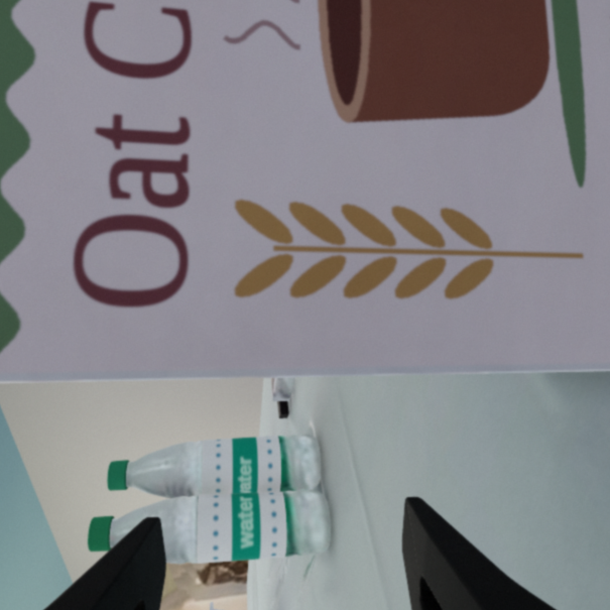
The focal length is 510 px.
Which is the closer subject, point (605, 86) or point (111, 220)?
point (111, 220)

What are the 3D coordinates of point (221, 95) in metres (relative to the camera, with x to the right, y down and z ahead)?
(-0.017, -0.043, 0.105)

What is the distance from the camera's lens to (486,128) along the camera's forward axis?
114mm

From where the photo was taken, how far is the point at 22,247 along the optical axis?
95 millimetres

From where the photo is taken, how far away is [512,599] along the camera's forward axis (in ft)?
0.220

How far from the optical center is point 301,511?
51.3cm

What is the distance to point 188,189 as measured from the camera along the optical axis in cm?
10.1

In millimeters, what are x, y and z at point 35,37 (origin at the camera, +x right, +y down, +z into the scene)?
(-53, -52, 100)

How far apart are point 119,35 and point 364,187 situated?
5.8 cm

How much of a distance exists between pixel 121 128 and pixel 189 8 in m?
0.030

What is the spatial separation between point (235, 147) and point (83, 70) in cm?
3.3

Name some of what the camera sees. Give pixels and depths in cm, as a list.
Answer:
- clear water bottle (197,542): 48.1 cm

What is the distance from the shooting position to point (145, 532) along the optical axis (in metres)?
0.096

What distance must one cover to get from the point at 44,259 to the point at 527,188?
0.102 metres

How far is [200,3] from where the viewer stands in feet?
0.349

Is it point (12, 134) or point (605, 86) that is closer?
point (12, 134)

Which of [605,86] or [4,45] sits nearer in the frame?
[4,45]

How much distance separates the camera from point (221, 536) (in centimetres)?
48.6
